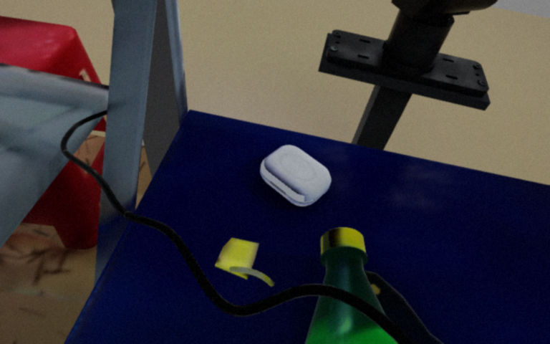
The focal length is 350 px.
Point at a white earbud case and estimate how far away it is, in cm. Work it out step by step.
Position in the image: (309, 176)
Edges: (270, 154), (321, 195)
Size in pixels = √((321 − 270)² + (195 − 154)²) = 65 px
True size ≈ 5.8 cm
Depth = focal length × true size / size in pixels = 350 × 5.8 / 65 = 31.2 cm
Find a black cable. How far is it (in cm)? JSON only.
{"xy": [324, 289], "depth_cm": 12.7}
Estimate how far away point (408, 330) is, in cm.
22.5
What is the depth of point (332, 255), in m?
0.23
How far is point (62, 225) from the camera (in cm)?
90.2
